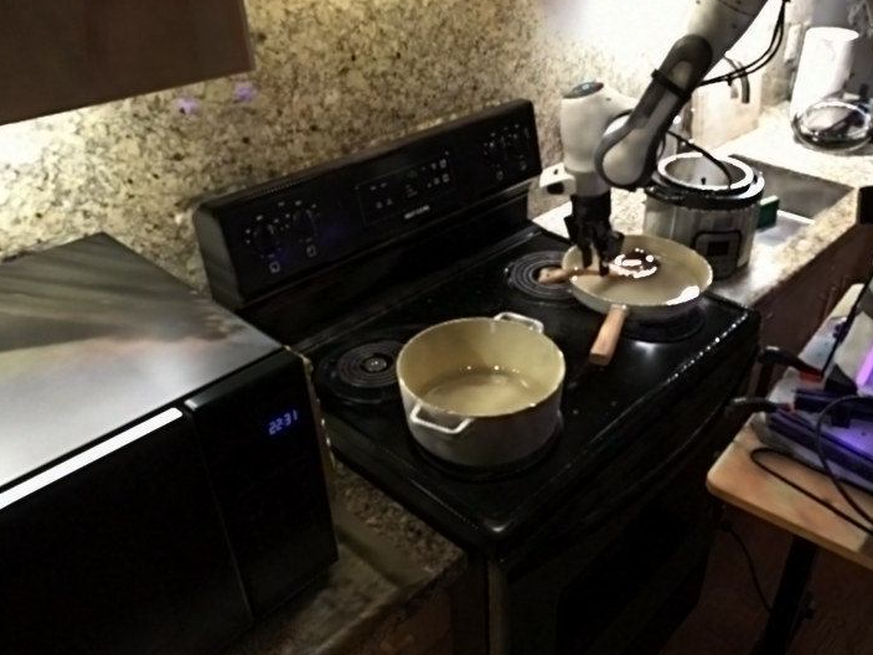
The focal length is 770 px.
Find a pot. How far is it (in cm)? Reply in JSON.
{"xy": [452, 377], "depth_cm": 123.0}
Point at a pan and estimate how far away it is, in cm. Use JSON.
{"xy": [669, 285], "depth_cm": 150.5}
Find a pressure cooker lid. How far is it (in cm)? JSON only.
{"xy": [840, 119], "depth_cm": 242.8}
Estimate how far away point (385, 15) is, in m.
1.364
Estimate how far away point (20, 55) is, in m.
0.714
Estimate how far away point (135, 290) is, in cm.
94.0
